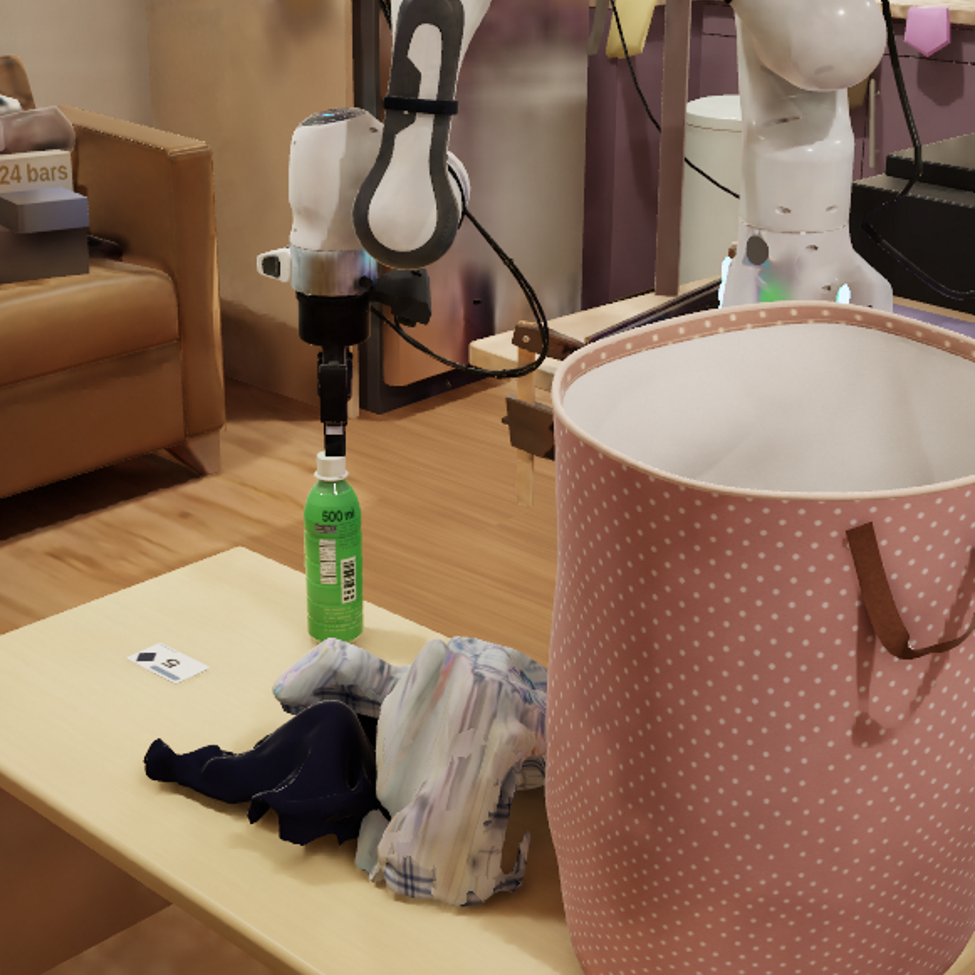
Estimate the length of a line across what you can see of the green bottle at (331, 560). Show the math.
Actual span: about 6.1 cm
Edge pixels: (305, 561), (362, 560)
Span in the image = sqrt((362 - 305)^2 + (561 - 560)^2) = 57 px
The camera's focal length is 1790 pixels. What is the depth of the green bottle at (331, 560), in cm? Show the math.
Distance from the camera = focal length * actual span / span in the image = 1790 * 6.1 / 57 = 191.6 cm
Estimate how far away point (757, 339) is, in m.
1.486
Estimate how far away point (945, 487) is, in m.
1.170
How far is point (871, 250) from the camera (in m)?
2.206
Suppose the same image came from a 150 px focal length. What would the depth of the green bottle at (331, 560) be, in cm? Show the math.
Distance from the camera = focal length * actual span / span in the image = 150 * 6.1 / 57 = 16.1 cm
